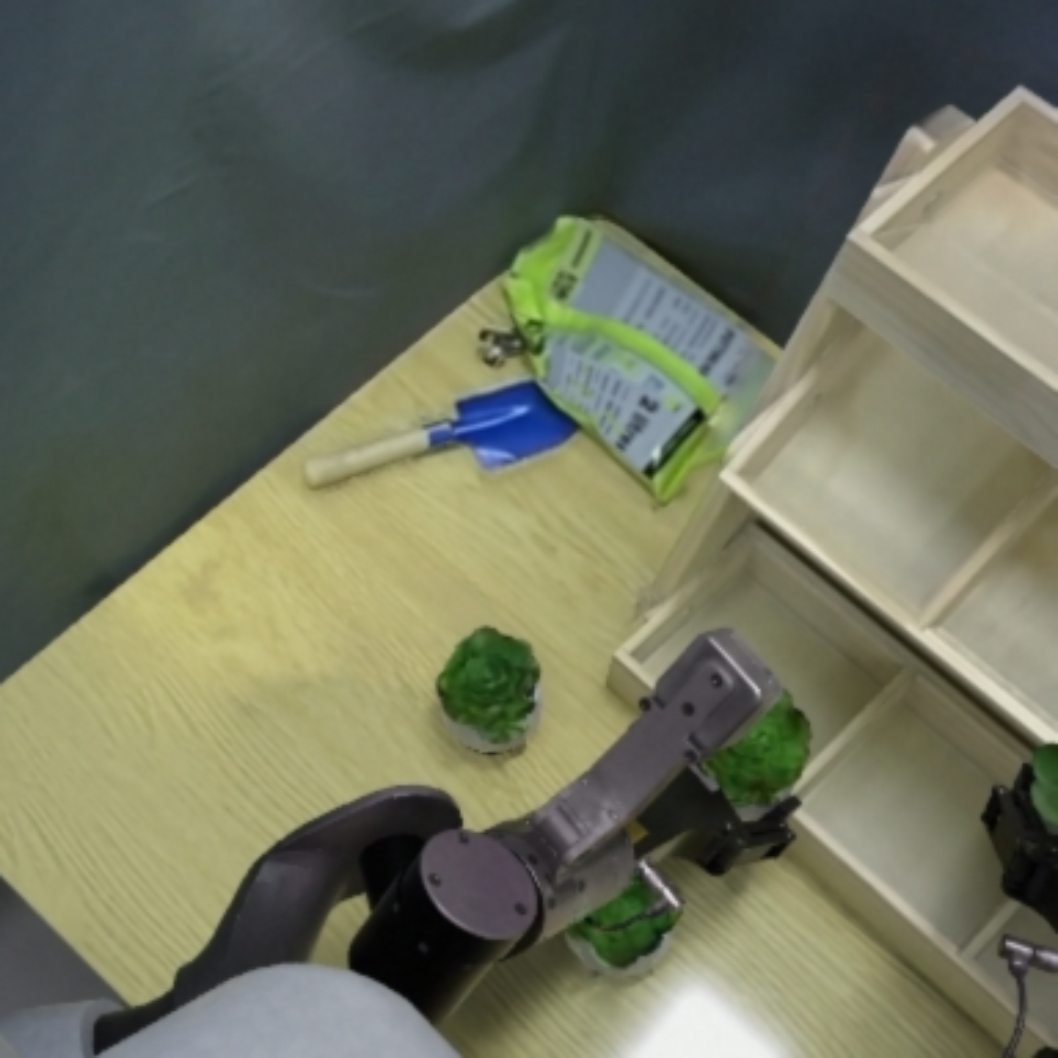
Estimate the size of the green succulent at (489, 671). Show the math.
Physical size ≈ 8.2 cm
Opposite edges: (489, 626), (489, 754)
Size in the image = 754 - 626 = 128 px
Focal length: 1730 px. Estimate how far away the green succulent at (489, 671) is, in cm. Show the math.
Depth = focal length · physical size / size in the image = 1730 · 8.2 / 128 = 110.8 cm
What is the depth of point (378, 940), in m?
0.777
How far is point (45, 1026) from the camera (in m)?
0.809
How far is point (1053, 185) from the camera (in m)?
0.872
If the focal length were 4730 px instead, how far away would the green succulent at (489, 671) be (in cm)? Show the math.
Depth = focal length · physical size / size in the image = 4730 · 8.2 / 128 = 303.0 cm
